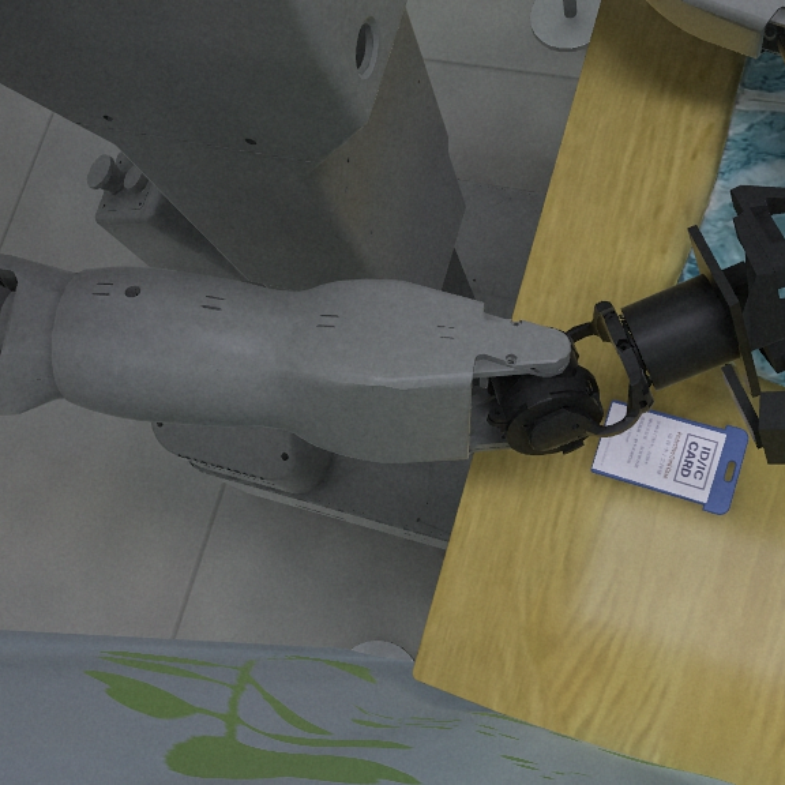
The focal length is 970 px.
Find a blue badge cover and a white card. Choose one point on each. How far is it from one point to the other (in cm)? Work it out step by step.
Blue badge cover: at (718, 491), depth ≈ 71.4 cm
White card: at (641, 449), depth ≈ 73.4 cm
Offset across the image ≈ 6.0 cm
Depth offset = 73.4 - 71.4 = 2.0 cm
Distance = √(offset across the image² + depth offset²) = √(6.0² + 2.0²) = 6.3 cm
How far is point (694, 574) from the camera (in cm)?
70.6
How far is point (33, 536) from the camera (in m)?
1.678
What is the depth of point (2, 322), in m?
0.655
